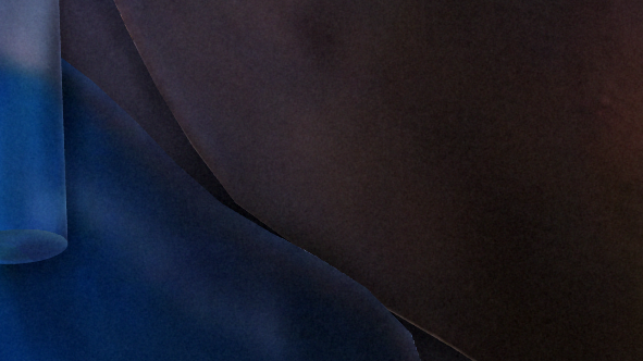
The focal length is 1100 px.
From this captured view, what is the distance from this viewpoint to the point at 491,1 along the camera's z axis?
0.723 ft

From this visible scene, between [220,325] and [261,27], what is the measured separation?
2.72 inches

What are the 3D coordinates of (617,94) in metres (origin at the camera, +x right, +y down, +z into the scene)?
(0.054, -0.016, 0.211)

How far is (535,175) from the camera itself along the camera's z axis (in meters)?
0.209

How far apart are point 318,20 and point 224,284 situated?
6.4cm

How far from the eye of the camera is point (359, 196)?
212mm

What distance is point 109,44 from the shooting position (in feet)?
0.817

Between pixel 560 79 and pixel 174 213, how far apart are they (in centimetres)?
7.9

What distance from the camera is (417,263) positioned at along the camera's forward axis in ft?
0.677

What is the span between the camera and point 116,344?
0.177 metres

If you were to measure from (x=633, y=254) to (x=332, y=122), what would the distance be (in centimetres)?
5.9

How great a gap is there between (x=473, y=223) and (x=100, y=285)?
0.070 metres

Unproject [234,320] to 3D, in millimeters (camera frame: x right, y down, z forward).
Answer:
(-15, 23, 185)

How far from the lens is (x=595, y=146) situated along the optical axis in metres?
0.210

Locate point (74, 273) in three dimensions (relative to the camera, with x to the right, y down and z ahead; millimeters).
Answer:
(-41, 15, 180)

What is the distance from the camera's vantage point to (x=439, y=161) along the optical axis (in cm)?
21.1

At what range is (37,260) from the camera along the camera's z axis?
175 millimetres
